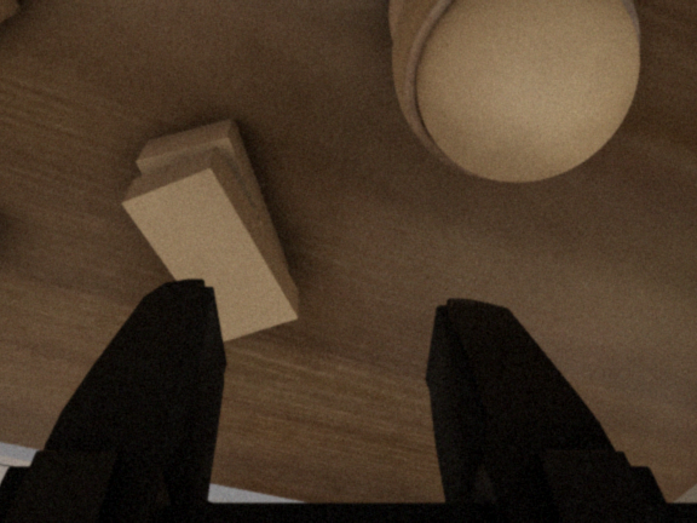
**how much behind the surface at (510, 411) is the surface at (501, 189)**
roughly 123 millimeters

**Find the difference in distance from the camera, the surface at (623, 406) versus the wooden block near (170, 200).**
roughly 110 millimeters

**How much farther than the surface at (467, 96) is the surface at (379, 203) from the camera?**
roughly 97 millimeters

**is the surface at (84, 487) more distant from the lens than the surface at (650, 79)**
no

